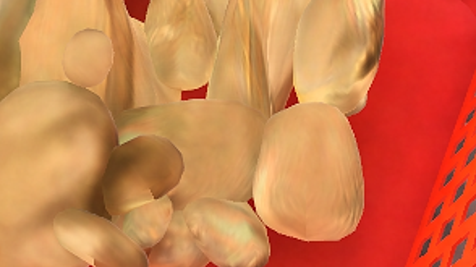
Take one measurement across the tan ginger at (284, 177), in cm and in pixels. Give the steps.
Actual size ≈ 4.2 cm
Endpoints: (167, 195), (360, 166)
Apparent size = sqrt((360 - 167)^2 + (195 - 166)^2) = 195 px
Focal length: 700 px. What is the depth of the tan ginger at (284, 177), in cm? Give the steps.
Depth = focal length * actual size / apparent size = 700 * 4.2 / 195 = 15.1 cm
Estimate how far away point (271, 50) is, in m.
0.17
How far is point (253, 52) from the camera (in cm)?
16.0
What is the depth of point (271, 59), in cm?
17.1
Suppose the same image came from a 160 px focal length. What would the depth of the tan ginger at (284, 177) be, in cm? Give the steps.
Depth = focal length * actual size / apparent size = 160 * 4.2 / 195 = 3.4 cm
